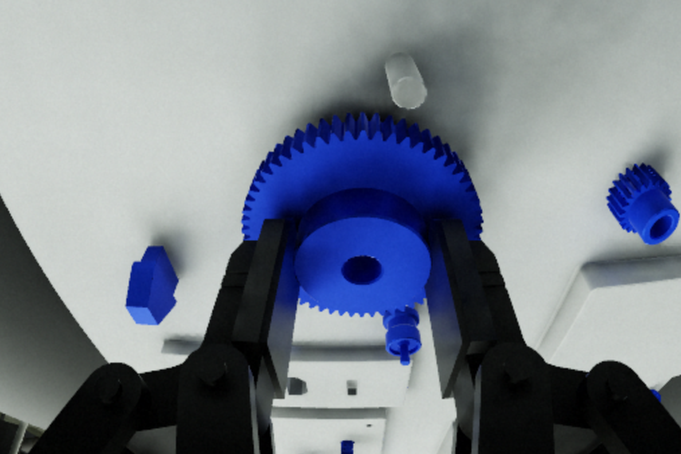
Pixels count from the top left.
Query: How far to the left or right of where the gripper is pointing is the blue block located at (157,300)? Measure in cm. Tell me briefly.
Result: 6.9 centimetres left to line up with the blue block located at (157,300).
